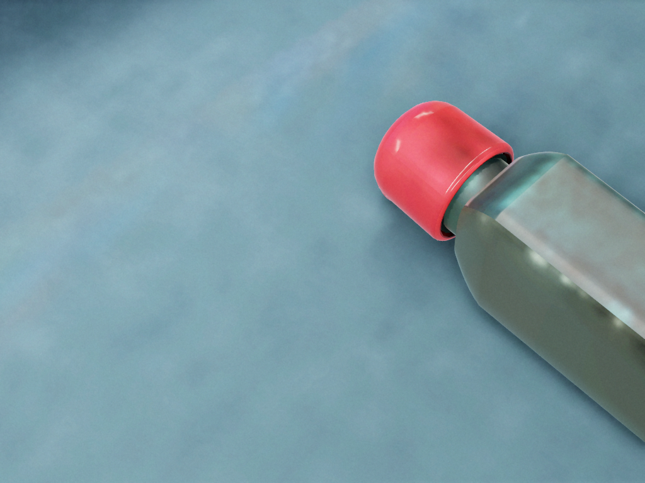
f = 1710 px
closest between the point at column 170, row 178 and the point at column 615, row 327: the point at column 615, row 327
distance from camera to the point at column 409, row 432: 40.1 cm
camera depth of the point at column 22, row 381: 41.4 cm
the point at column 637, row 477 depth value: 39.2 cm
the point at column 353, row 399 distance from lens: 40.7 cm
the point at column 273, row 348 distance from viewpoint: 41.6 cm
